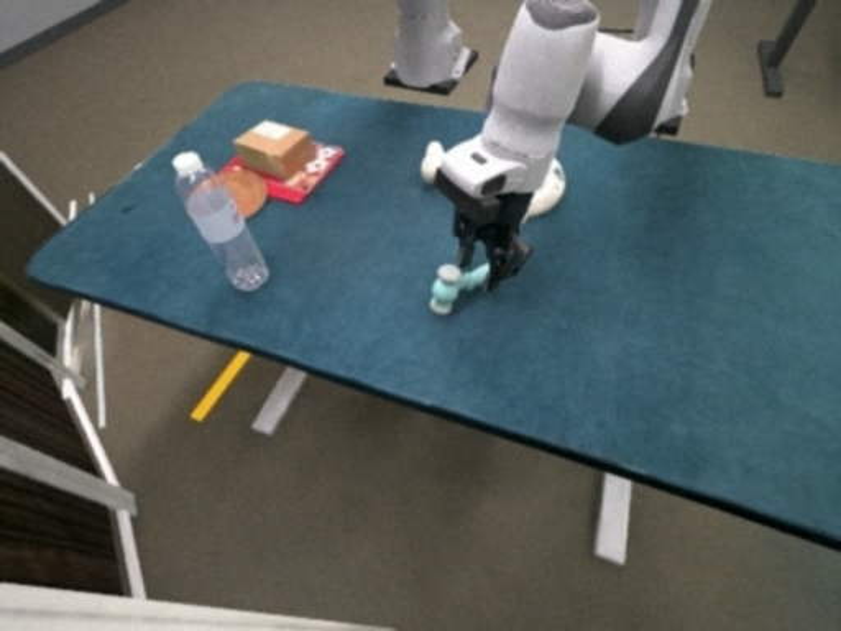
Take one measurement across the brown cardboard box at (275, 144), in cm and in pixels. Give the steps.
True size ≈ 10.3 cm
Opposite edges: (266, 173), (282, 124)
Size in the image = √((282 - 266)² + (173 - 124)²) = 52 px
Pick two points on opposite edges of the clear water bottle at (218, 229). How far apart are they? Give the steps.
True size ≈ 5.7 cm
Opposite edges: (205, 238), (241, 216)
Size in the image = √((241 - 205)² + (238 - 216)²) = 42 px
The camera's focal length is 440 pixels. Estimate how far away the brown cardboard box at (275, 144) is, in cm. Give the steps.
Distance from the camera = focal length · true size / size in the image = 440 · 10.3 / 52 = 87.2 cm
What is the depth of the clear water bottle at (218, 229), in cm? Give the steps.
Distance from the camera = focal length · true size / size in the image = 440 · 5.7 / 42 = 59.7 cm
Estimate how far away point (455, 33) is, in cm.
102.2
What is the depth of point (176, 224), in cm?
81.0
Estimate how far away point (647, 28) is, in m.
0.784
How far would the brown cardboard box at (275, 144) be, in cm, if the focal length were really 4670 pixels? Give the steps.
Distance from the camera = focal length · true size / size in the image = 4670 · 10.3 / 52 = 925.0 cm
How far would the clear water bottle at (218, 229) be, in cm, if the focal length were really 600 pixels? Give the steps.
Distance from the camera = focal length · true size / size in the image = 600 · 5.7 / 42 = 81.4 cm
